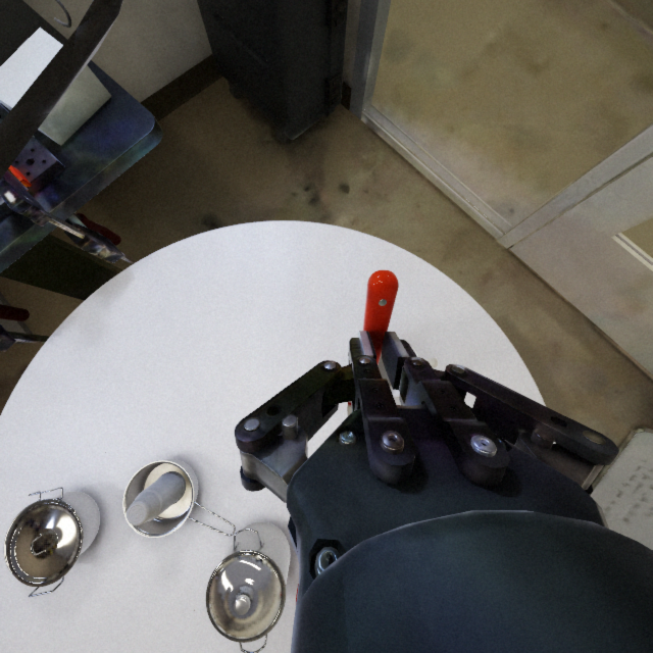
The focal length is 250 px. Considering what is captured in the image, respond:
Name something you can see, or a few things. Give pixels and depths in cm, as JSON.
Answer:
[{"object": "tall silver pot", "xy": [264, 542], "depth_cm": 32.9}, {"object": "silver lid", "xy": [250, 598], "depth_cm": 29.2}, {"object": "silver container", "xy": [91, 523], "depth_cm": 35.2}, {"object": "grey shaker bottle", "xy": [172, 488], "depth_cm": 35.2}, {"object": "silver pan", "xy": [171, 517], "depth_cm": 37.1}]

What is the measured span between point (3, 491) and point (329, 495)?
2.009 ft

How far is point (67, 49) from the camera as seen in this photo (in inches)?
2.81

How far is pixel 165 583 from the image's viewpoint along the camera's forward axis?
35.8 centimetres

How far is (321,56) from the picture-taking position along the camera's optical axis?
3.404 ft

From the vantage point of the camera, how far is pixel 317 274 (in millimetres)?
442

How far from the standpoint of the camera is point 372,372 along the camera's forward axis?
116 mm

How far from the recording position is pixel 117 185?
1.279 meters

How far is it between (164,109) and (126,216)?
64.1cm

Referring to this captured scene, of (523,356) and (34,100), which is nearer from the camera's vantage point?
(34,100)

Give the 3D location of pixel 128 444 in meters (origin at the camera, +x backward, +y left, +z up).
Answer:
(-0.388, 0.311, -0.185)

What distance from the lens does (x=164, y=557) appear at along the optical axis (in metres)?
0.363

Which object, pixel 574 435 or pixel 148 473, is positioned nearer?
pixel 574 435

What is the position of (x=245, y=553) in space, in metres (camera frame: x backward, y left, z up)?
(-0.306, 0.100, -0.280)

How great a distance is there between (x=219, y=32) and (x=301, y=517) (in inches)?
68.37

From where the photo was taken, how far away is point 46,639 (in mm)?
344

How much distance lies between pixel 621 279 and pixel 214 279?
1.468 meters

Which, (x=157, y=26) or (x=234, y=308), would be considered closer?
(x=234, y=308)
